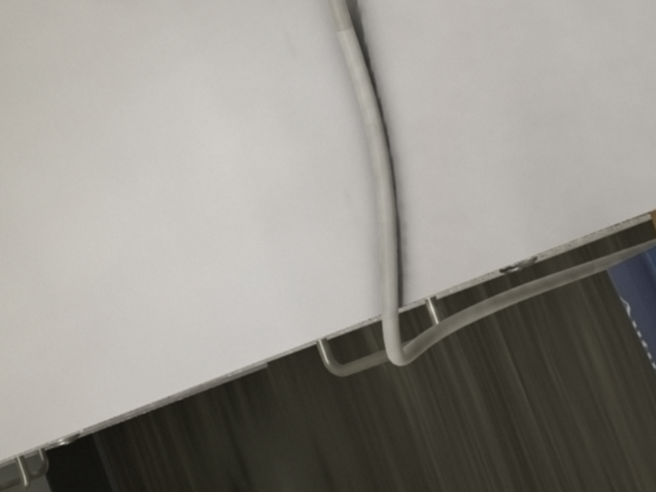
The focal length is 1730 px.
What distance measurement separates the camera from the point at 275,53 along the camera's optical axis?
102.6 cm

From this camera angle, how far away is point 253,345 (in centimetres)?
107.8

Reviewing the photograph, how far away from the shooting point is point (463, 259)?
0.97 metres

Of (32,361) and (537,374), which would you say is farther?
(537,374)

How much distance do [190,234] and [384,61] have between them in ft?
0.63

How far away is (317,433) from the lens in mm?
2212

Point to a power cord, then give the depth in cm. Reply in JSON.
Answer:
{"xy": [383, 183], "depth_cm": 98.4}

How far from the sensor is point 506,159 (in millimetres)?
942

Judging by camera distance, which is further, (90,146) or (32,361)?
(32,361)

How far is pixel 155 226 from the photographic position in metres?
1.11

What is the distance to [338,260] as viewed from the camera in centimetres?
102.5

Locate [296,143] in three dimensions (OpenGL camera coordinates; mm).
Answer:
(-19, 61, -1028)

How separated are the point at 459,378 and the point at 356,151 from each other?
1.09 m

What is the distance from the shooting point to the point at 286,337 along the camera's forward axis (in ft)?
3.48

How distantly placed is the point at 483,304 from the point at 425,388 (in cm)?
99.1

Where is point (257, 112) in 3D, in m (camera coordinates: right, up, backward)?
(-0.042, 0.080, -1.042)

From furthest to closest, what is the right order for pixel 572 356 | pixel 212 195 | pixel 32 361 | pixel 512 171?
pixel 572 356 > pixel 32 361 > pixel 212 195 > pixel 512 171

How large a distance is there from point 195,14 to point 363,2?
0.13m
